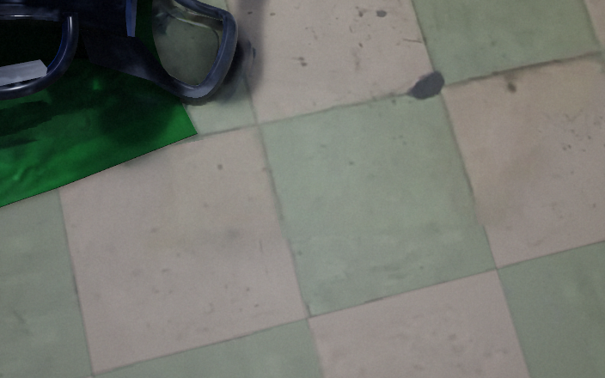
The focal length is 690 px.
Operator: Camera-to-spot at column 510, row 244 range? (Unit: inches) Tell me briefly.
Robot: 40.9 in or so.
Operator: Tell me the distance from the viewpoint to the spot at column 540, row 262. (Unit: inches) Tell me briefly.
Robot: The spot at column 540, row 262 sits about 40.9 in away.
Operator: Estimate how far from the lens the spot at column 338, row 19 is. (Unit: inches) Tell me briefly.
Robot: Approximately 42.8 in.
Operator: How far does the spot at column 491, row 233 sit from the spot at column 540, row 262? (Unit: inches) Tell me briefly.
Robot: Straight line: 3.3 in.
